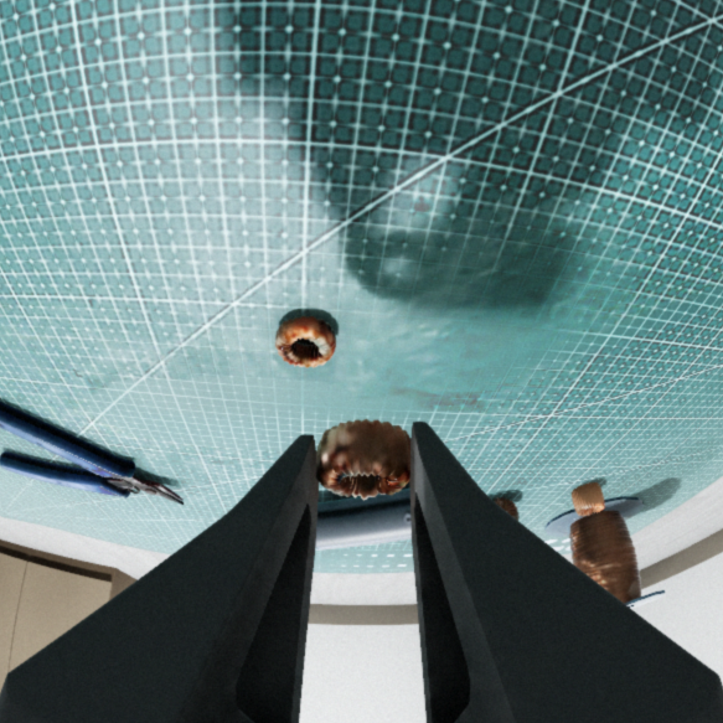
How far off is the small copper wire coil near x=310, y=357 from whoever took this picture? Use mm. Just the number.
133

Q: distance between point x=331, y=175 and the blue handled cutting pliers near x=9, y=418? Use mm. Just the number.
188

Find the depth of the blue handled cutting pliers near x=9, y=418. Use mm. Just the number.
167

